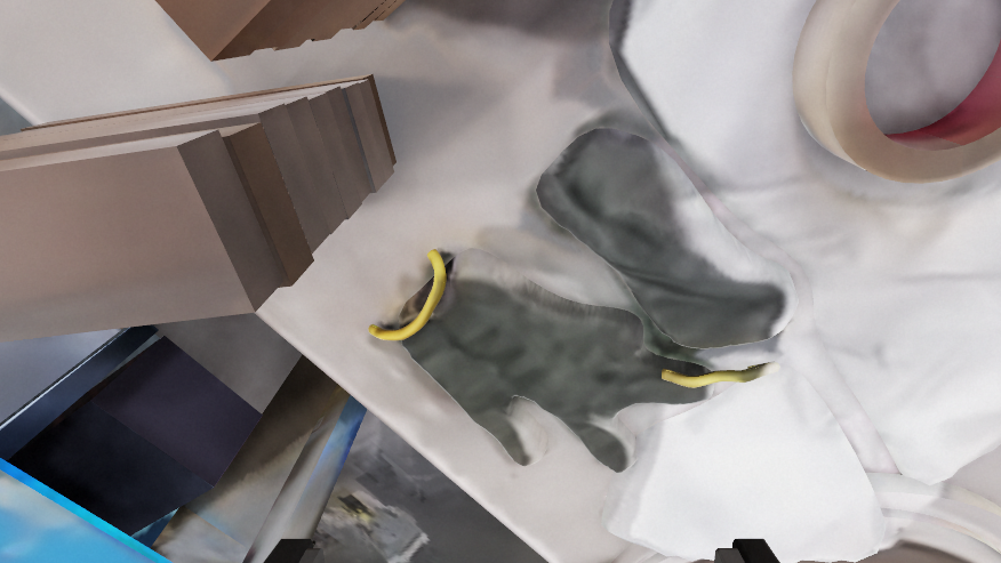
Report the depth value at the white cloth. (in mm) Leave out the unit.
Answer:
364
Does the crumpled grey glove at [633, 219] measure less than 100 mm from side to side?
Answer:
Yes.
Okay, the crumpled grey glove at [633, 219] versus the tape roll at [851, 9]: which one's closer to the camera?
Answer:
tape roll
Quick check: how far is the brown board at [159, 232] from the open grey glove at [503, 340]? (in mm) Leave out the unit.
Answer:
211
